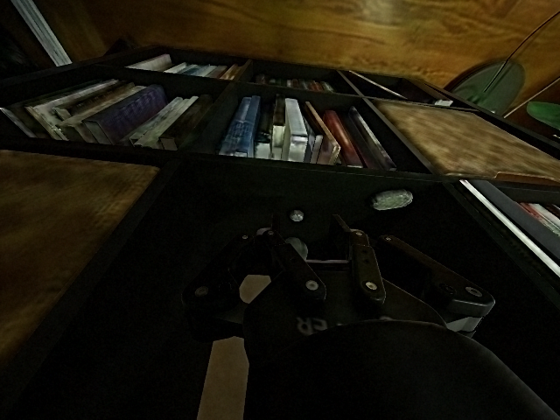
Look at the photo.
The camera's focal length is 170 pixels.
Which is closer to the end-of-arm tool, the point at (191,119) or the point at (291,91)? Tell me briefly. closer: the point at (191,119)
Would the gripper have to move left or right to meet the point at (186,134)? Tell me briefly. My answer: left.
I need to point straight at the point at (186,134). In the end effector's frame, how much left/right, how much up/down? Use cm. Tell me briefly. Go 20.9 cm left and 9.1 cm up.
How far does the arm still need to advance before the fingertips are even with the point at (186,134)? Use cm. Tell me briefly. Roughly 21.9 cm.
